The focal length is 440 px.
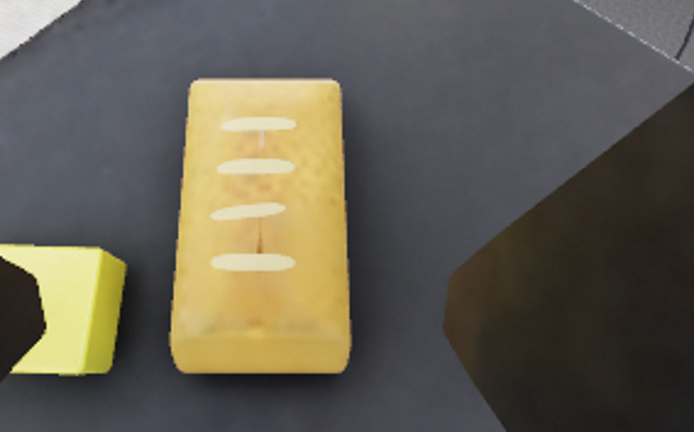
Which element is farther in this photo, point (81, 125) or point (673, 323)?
point (81, 125)

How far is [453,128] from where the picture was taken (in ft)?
0.561

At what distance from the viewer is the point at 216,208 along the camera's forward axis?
0.387ft

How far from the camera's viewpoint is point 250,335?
0.366ft

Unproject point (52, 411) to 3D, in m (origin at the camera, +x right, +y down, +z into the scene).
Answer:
(-0.090, 0.059, 0.122)

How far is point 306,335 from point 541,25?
0.518 feet

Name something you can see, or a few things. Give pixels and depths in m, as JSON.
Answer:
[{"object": "orange brown bread", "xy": [267, 240], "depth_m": 0.115}]

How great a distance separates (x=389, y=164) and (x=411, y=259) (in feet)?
0.115

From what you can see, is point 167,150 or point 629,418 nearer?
point 629,418

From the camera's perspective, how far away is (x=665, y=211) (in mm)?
39

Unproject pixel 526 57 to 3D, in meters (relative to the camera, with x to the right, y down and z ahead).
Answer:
(0.067, -0.062, 0.185)

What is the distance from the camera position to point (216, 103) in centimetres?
12.8

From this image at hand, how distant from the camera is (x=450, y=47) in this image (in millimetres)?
182

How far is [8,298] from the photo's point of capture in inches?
2.49

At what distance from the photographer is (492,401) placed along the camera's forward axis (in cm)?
6.6

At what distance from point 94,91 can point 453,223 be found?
14.0 centimetres

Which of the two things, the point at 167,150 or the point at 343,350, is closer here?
the point at 343,350

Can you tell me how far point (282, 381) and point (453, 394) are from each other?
0.172 feet
